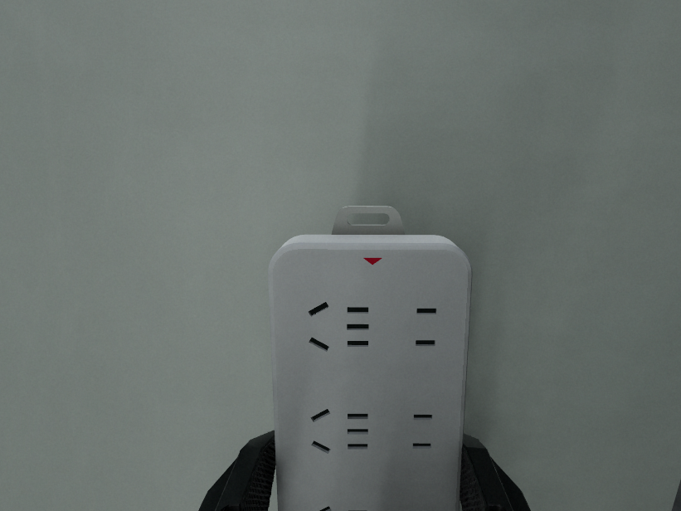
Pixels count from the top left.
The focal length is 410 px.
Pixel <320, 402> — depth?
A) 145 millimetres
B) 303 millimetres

A

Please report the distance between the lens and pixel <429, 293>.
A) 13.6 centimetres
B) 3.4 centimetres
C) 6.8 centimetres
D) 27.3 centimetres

A

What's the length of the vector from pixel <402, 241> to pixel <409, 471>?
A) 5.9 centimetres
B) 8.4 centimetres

B

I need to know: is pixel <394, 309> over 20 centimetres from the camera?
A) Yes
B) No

B

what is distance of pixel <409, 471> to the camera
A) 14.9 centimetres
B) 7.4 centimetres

A

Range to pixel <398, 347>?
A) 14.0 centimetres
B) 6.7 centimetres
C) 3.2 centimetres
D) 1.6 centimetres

A

